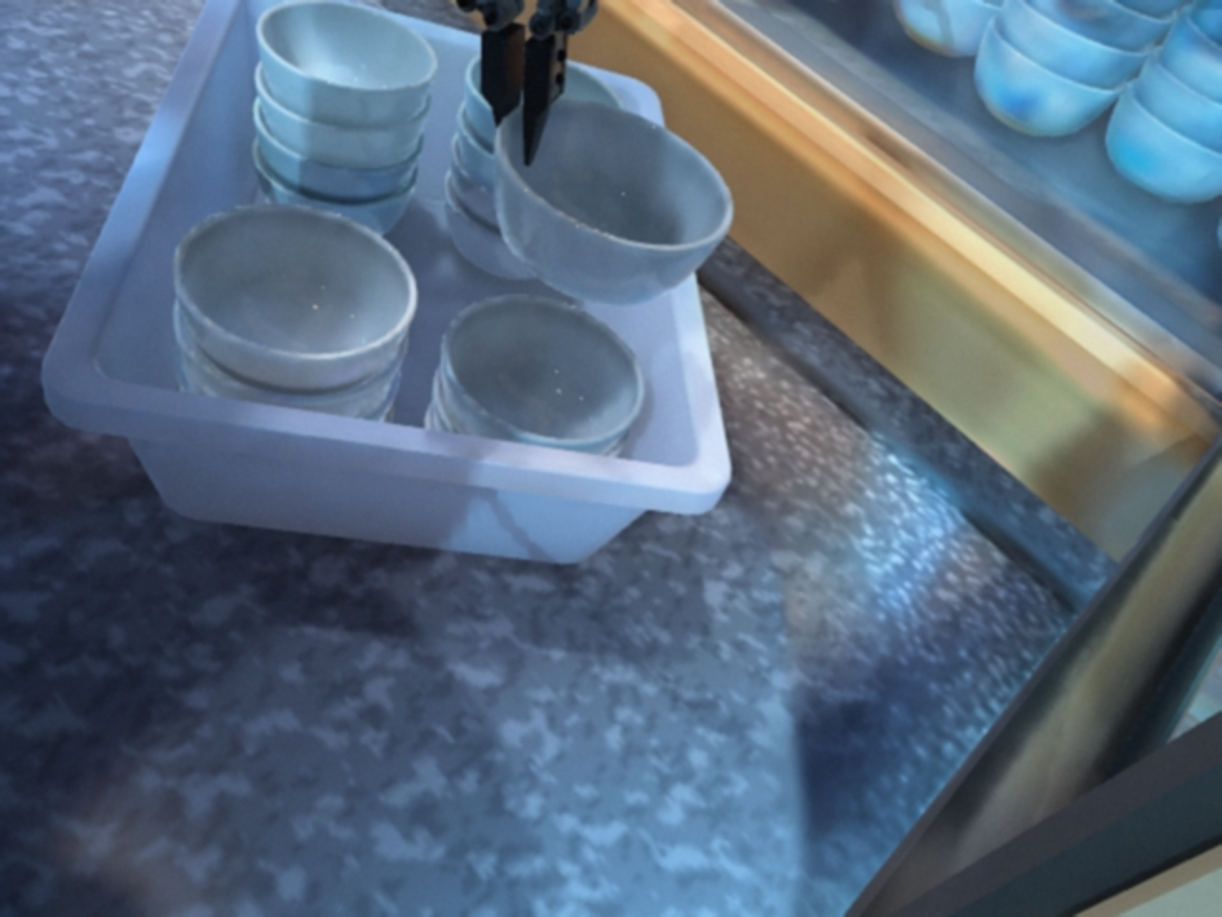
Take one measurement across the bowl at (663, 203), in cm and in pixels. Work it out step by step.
Real size ~ 10.2 cm
Edges: (494, 151), (708, 257)
Size in the image = sqrt((708 - 494)**2 + (257 - 151)**2) = 239 px
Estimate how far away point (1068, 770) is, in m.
0.326
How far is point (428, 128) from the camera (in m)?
0.731
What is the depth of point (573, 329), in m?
0.565
